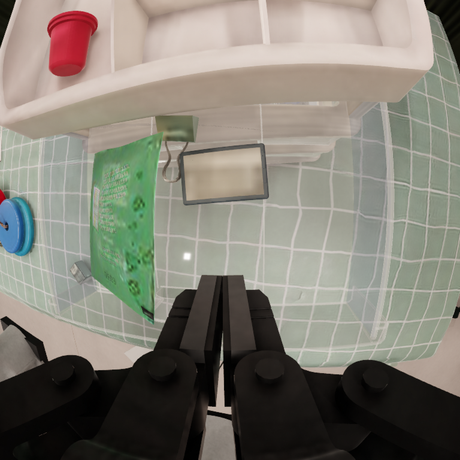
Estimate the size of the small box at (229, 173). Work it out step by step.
Real size: about 5.1 cm
Endpoints: (180, 177), (267, 170)
Size in the image = sqrt((267 - 180)^2 + (177 - 170)^2) = 87 px
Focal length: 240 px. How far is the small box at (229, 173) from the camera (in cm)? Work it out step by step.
Depth = focal length * real size / size in the image = 240 * 5.1 / 87 = 14.1 cm
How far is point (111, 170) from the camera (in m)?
0.133
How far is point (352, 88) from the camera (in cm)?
7.3
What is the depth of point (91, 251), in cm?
16.2
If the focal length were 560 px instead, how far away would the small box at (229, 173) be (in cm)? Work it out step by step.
Depth = focal length * real size / size in the image = 560 * 5.1 / 87 = 32.8 cm
